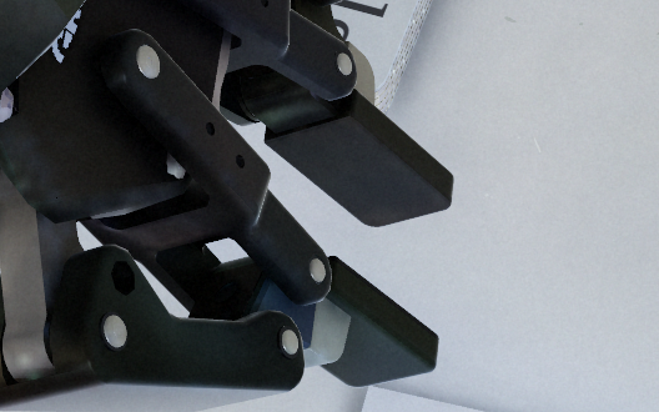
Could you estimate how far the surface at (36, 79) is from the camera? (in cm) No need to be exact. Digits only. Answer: 37
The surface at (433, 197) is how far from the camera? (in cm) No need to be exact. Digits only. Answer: 47
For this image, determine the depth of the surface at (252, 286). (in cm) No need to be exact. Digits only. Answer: 42
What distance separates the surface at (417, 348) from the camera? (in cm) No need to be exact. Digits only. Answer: 45
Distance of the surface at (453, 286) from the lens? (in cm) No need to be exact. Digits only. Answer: 54
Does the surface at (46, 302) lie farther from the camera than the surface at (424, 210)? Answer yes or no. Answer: No.
